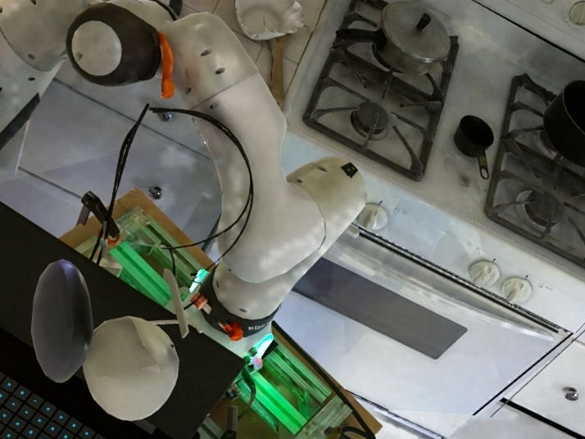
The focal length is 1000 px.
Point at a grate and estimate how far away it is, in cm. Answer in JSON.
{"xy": [522, 82], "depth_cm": 224.5}
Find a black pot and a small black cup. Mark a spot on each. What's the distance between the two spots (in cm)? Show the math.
Black pot: pixel (577, 120), depth ≈ 221.3 cm
Small black cup: pixel (470, 141), depth ≈ 201.8 cm
Difference in the image plane ≈ 27.6 cm
Depth difference = 221.3 − 201.8 = 19.5 cm
Straight-line distance = √(difference in the image plane² + depth difference²) = √(27.6² + 19.5²) = 33.8 cm
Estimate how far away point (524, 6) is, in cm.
214.4
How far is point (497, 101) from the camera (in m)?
2.188
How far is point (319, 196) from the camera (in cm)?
135.1
